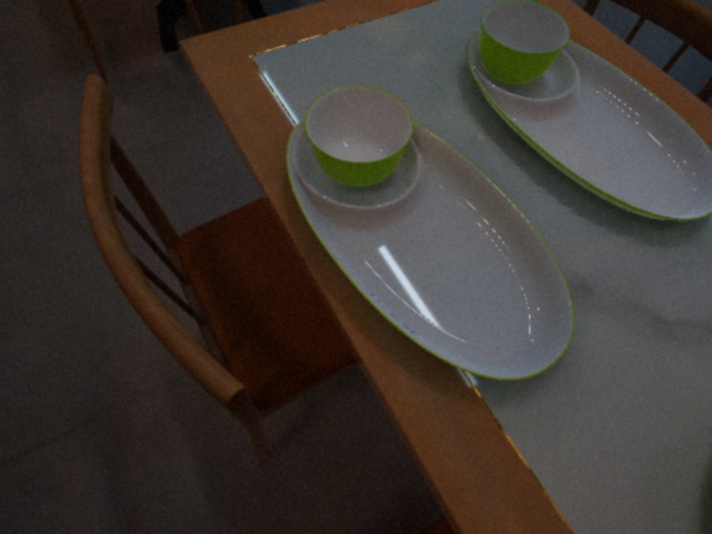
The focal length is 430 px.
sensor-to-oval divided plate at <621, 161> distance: 52.8 centimeters
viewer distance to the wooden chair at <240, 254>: 80.2 centimeters
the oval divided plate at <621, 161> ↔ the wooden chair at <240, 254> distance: 61.3 centimeters
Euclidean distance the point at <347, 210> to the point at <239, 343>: 37.2 centimeters
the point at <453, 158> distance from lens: 49.4 centimeters
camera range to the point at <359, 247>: 45.7 centimeters
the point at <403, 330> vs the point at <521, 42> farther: the point at <521, 42>
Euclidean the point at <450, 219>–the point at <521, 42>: 32.0 centimeters
